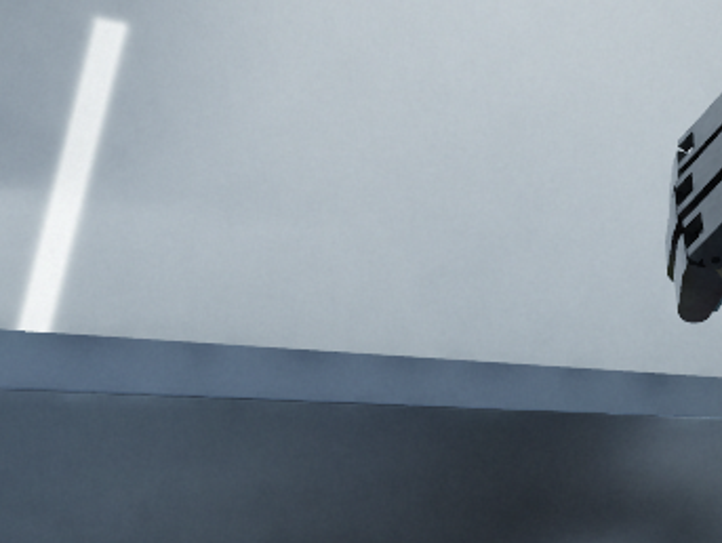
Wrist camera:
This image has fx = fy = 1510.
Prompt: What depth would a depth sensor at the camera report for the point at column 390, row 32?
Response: I'd say 1.44 meters.

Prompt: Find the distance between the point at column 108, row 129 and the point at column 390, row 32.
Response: It's about 0.30 meters.

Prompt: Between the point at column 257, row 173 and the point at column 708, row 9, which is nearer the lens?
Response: The point at column 257, row 173 is closest.

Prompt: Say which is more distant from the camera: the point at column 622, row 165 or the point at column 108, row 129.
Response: Probably the point at column 622, row 165.

